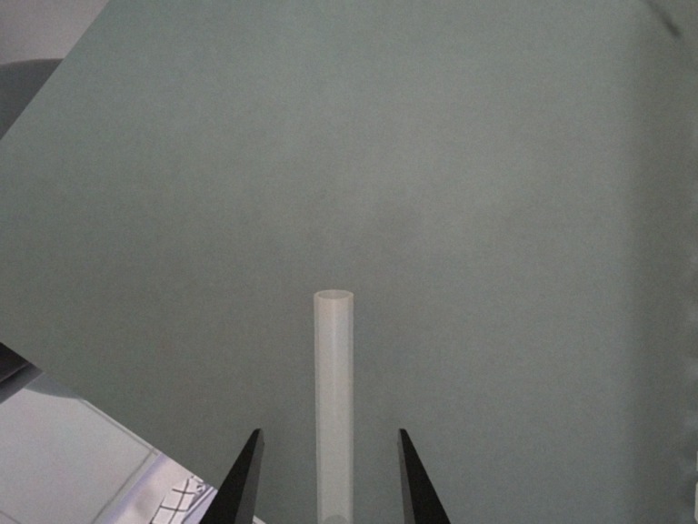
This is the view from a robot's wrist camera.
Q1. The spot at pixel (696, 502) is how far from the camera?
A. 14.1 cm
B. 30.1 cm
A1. A

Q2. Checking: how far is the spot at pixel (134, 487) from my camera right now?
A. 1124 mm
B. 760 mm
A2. B

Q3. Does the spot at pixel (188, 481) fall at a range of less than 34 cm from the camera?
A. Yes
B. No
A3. B

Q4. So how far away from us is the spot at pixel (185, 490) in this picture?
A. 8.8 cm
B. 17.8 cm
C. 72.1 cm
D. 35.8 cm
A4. C

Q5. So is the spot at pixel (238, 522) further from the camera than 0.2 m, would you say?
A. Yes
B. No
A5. B

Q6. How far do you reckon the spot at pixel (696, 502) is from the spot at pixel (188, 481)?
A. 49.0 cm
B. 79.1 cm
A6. B

